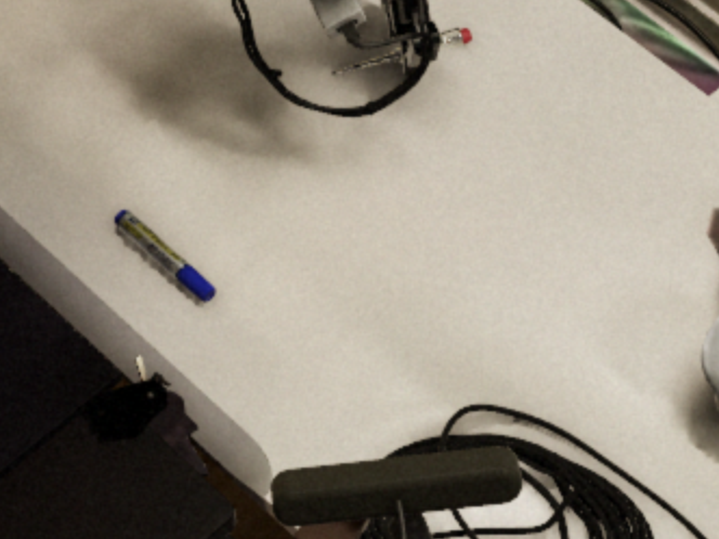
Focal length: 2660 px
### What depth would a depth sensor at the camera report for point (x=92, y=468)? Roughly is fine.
approximately 2.3 m

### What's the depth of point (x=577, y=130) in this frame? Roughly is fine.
approximately 2.5 m

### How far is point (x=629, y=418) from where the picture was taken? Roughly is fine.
approximately 2.4 m

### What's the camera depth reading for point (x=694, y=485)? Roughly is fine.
approximately 2.3 m

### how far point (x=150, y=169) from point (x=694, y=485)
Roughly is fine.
approximately 0.6 m

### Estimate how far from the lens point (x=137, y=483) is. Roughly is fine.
approximately 2.3 m

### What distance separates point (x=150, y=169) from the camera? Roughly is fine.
approximately 2.5 m

